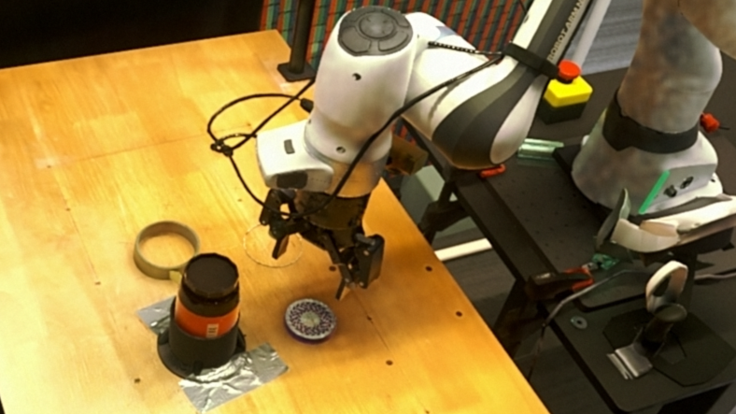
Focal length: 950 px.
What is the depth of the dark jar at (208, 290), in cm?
104.9
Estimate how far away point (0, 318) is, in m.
1.127
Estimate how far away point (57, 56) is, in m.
1.574
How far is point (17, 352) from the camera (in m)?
1.097
